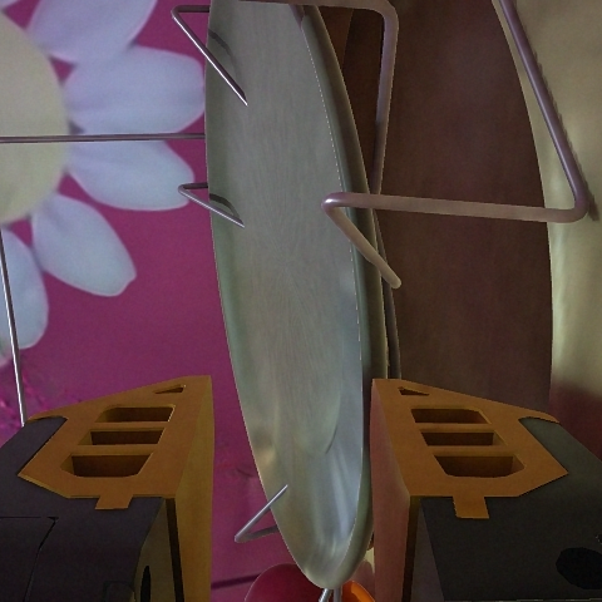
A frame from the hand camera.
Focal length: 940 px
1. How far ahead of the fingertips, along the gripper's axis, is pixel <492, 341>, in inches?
~3.0 in
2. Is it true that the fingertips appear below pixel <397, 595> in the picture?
no
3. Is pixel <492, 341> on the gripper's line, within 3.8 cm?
no
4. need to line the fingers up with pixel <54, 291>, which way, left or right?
left
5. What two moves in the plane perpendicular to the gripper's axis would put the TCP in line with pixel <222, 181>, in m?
left: 0.023 m and down: 0.017 m
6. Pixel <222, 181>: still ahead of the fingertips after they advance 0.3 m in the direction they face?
no
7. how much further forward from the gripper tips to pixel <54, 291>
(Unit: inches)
~7.0 in
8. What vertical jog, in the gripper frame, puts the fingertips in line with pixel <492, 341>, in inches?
down: 1.2 in
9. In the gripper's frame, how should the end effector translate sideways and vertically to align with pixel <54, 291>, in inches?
left: 3.6 in and down: 2.8 in
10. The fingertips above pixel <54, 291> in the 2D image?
no
